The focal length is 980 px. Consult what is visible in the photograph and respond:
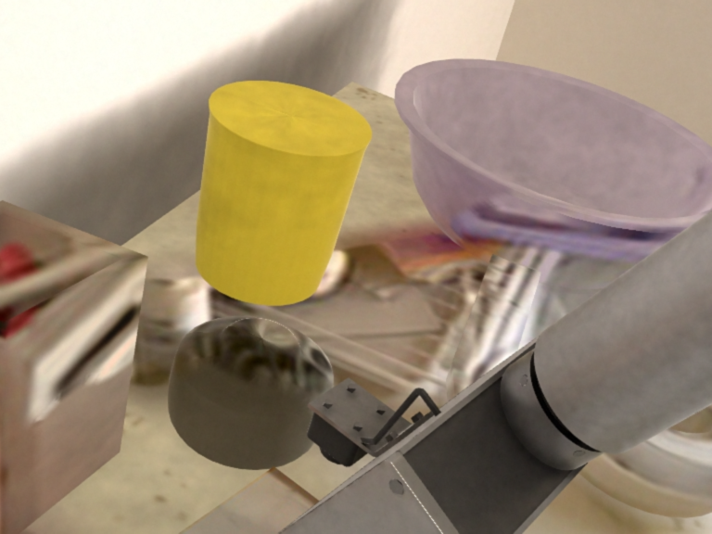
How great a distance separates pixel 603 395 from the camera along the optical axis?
30.1 centimetres

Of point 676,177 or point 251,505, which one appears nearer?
point 251,505

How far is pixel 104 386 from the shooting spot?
1.549ft

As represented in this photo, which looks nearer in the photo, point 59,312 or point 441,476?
point 441,476

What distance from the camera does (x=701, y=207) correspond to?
2.648 feet

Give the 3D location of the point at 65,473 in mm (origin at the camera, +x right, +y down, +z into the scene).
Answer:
(-141, 100, 475)

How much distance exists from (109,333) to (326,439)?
0.123 m

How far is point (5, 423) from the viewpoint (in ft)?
1.341

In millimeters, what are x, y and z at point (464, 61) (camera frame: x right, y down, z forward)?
(99, -189, 904)

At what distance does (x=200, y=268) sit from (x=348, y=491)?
38.7 centimetres

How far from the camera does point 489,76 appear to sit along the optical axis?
91.1 cm

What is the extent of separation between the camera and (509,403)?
0.331 meters

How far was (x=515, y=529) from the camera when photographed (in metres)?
0.306

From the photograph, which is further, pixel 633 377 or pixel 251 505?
pixel 251 505

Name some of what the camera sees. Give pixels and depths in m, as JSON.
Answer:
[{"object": "yellow tub", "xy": [286, 180], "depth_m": 0.605}, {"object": "dark pot", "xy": [249, 405], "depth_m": 0.509}]

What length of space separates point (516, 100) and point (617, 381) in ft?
2.171

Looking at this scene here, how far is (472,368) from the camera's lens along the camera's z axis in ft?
2.071

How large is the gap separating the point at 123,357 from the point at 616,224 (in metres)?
0.373
